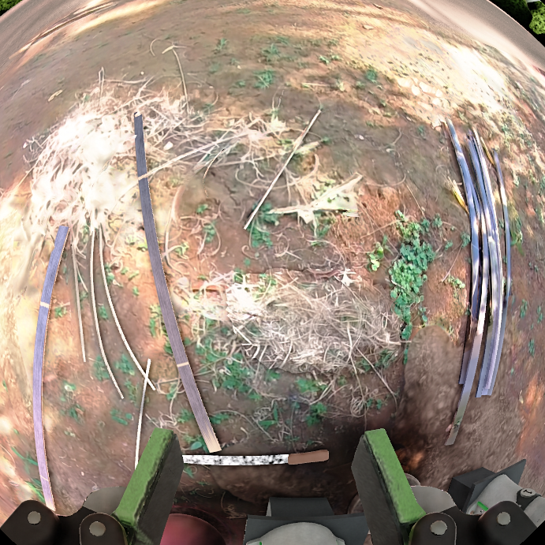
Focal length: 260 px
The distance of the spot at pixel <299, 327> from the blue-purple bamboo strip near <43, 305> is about 0.622 m.
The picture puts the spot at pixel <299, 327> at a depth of 0.513 m.
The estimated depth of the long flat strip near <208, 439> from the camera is 0.455 m.
